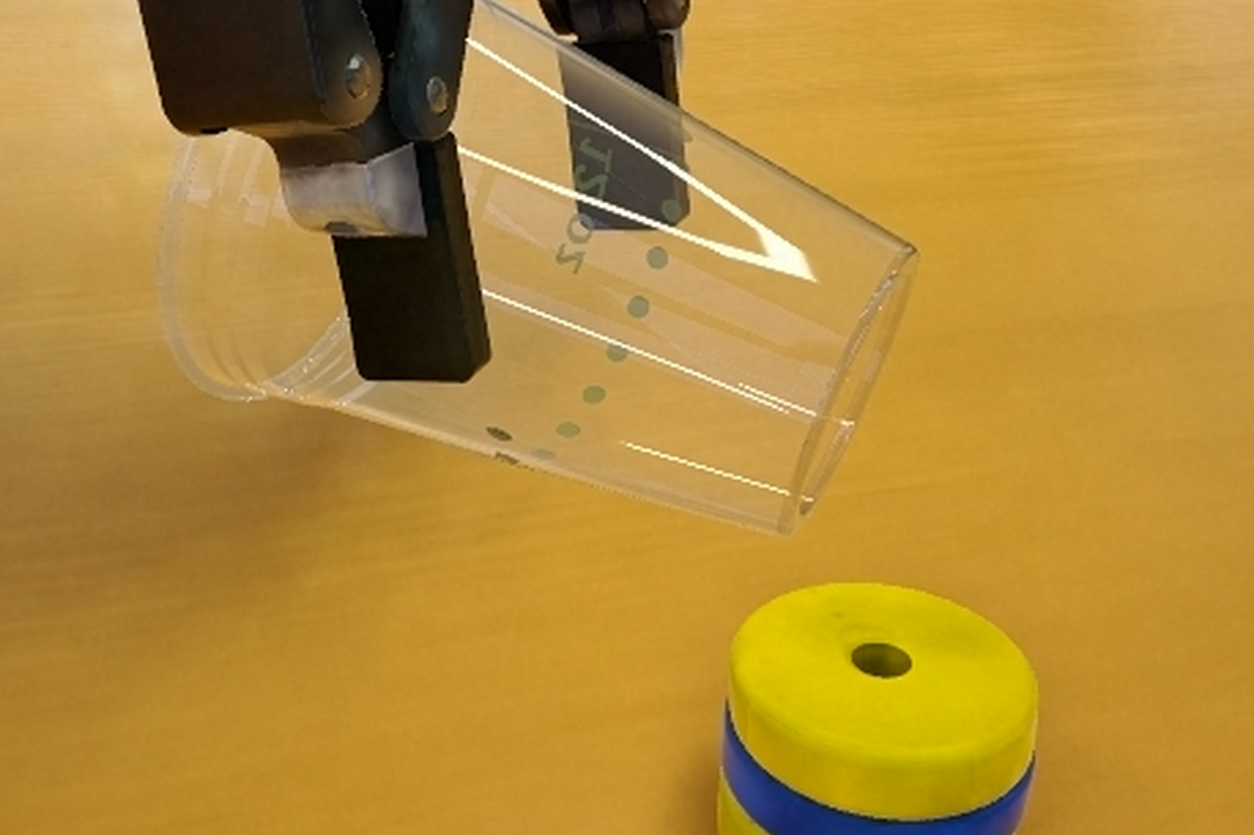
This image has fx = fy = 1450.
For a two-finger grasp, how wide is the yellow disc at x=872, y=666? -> About 1.4 in.
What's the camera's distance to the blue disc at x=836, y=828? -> 6.7 in.
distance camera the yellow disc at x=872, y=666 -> 7.2 in from the camera.
